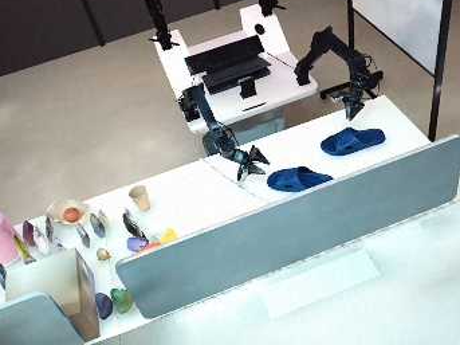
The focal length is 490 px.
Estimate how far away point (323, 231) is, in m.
1.69
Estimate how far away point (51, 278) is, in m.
1.68
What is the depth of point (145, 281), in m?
1.55
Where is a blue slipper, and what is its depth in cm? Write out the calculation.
Position in the image: (348, 136)
Edges: (321, 149), (380, 130)
Span in the image = √((380 − 321)² + (149 − 130)²) = 62 px
Physical span ≈ 27.8 cm
Distance = focal length × physical span / span in the image = 490 × 27.8 / 62 = 219.7 cm
